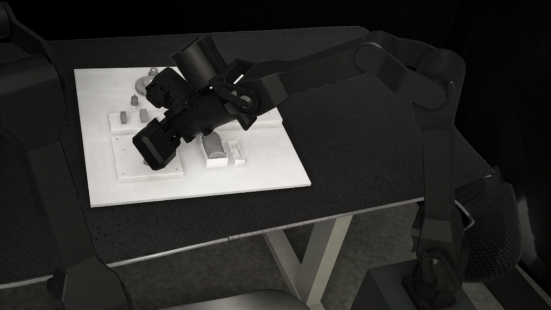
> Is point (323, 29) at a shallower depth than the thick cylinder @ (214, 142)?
No
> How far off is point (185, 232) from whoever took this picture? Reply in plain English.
Its depth is about 95.2 centimeters.
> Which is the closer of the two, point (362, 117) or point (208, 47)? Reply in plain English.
Should be point (208, 47).
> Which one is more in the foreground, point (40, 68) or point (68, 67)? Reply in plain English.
Point (40, 68) is closer.
